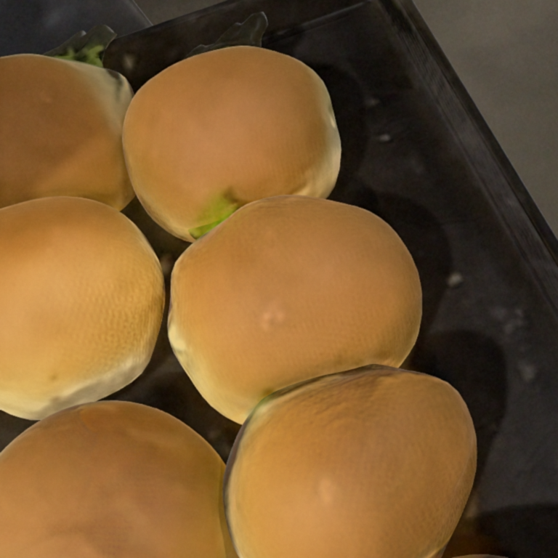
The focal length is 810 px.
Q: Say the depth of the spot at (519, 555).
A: 260 mm
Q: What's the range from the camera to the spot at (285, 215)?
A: 255 mm
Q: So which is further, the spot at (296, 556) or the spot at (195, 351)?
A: the spot at (195, 351)
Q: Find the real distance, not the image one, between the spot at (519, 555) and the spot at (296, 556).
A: 85 mm
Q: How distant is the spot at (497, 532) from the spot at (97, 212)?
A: 175 mm
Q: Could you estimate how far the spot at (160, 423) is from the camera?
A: 255 mm
